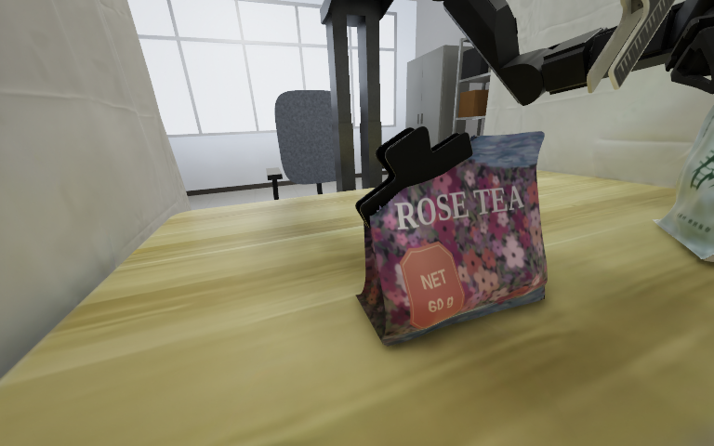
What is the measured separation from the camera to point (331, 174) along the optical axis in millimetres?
1680

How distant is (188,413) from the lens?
15.0cm

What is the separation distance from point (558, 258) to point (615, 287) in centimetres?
5.9

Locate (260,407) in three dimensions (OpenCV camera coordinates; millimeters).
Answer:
(-56, 108, 151)

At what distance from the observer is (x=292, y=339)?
199 millimetres

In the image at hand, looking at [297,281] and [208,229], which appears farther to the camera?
[208,229]

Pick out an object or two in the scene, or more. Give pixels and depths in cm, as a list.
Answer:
- black plastic clip (409, 169): 17.9 cm
- pink patterned tea pouch (471, 230): 20.1 cm

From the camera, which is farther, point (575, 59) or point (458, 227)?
point (575, 59)

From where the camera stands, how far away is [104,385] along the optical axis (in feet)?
0.555

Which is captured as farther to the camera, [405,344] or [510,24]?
[510,24]

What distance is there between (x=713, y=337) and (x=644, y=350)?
5.8cm

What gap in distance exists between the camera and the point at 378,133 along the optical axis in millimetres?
803

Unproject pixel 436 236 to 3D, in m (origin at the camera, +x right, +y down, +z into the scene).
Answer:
(0.058, 0.010, 0.187)

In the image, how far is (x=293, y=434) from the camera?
0.137 meters

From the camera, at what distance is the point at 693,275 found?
25.4 cm

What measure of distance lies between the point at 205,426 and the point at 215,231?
1.099ft

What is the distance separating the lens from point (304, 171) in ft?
5.321
